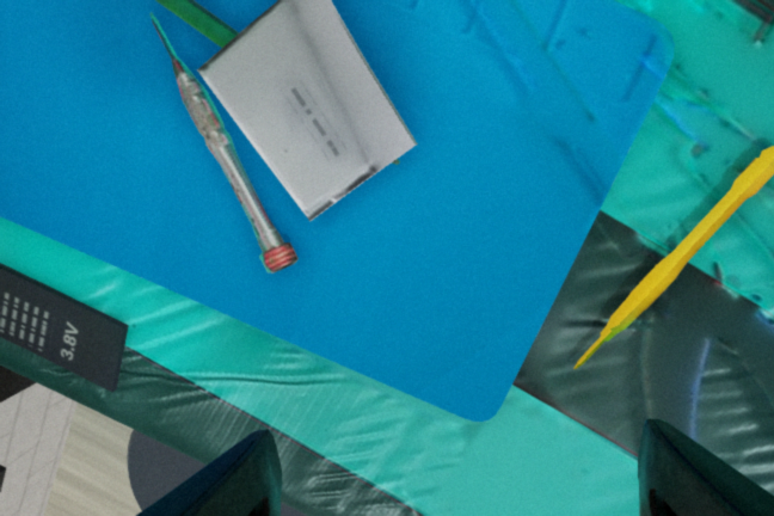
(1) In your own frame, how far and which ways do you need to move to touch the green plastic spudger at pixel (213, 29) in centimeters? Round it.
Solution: left: 10, up: 8, forward: 14
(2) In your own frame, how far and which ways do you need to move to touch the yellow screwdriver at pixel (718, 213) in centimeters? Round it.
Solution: right: 10, up: 1, forward: 11
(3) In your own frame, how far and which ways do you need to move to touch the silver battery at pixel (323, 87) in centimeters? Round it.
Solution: left: 5, up: 6, forward: 13
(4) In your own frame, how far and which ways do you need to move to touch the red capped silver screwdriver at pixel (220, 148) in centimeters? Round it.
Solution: left: 10, up: 3, forward: 14
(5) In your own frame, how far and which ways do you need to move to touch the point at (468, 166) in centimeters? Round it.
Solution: right: 1, up: 3, forward: 13
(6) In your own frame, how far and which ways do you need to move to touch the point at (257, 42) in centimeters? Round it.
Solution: left: 8, up: 7, forward: 14
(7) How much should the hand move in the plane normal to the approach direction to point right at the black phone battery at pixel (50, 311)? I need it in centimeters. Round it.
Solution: left: 21, down: 5
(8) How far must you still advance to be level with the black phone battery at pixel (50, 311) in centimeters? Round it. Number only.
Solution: 15
